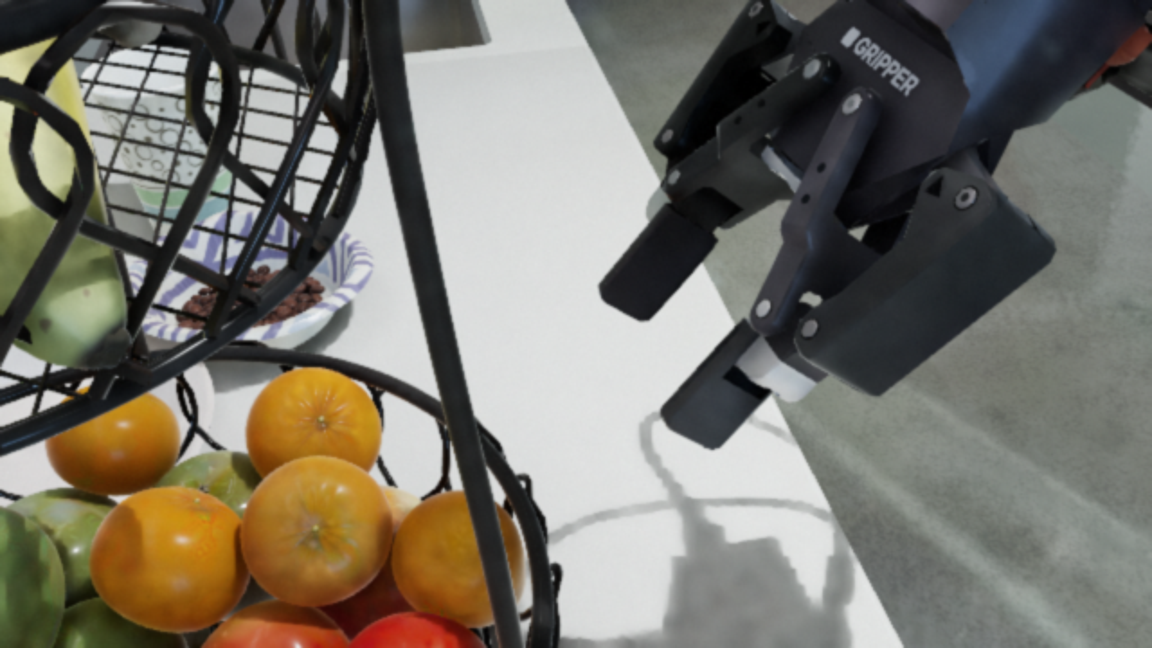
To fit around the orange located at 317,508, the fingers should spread 2.1 inches.
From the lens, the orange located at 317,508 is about 15.2 inches away.
